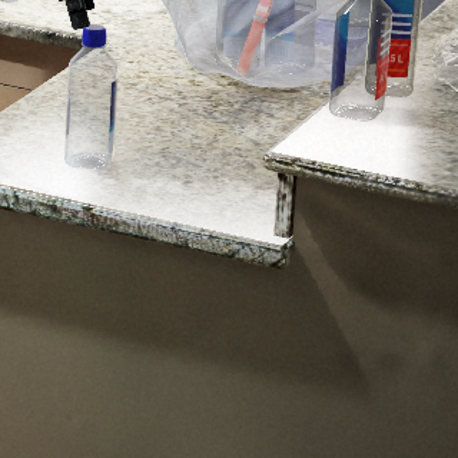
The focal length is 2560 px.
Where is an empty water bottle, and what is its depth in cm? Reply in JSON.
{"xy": [88, 152], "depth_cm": 324.3}
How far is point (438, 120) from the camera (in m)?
3.138
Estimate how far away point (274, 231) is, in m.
3.082
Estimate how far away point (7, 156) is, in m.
3.286
